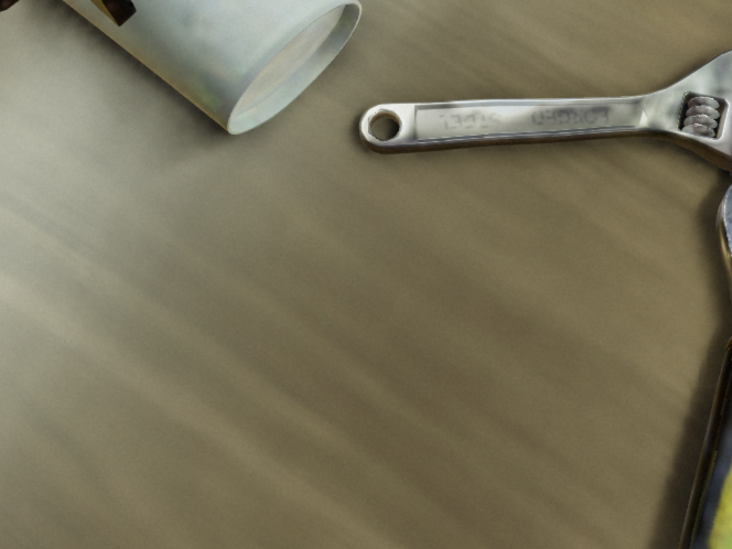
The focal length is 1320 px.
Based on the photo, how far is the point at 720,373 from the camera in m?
0.41

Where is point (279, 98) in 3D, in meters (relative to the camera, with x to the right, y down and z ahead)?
(-0.029, -0.059, 0.445)

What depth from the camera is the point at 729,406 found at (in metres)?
0.39

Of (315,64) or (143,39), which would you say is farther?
(315,64)

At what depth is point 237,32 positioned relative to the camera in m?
0.39

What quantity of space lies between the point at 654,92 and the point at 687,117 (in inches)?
0.55

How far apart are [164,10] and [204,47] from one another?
0.02 metres

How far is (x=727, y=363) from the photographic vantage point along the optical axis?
1.321 ft

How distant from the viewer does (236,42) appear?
39.0 cm

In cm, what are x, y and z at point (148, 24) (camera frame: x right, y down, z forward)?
(-6.6, -7.6, 40.0)

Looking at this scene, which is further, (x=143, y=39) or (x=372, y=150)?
(x=372, y=150)

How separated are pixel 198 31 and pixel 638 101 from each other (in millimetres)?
147

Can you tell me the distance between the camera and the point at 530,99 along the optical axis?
1.431 ft

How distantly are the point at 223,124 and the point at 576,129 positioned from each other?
0.12 meters

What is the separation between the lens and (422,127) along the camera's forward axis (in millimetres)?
436

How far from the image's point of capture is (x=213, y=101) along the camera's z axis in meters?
0.40

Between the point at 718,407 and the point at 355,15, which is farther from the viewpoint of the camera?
the point at 355,15
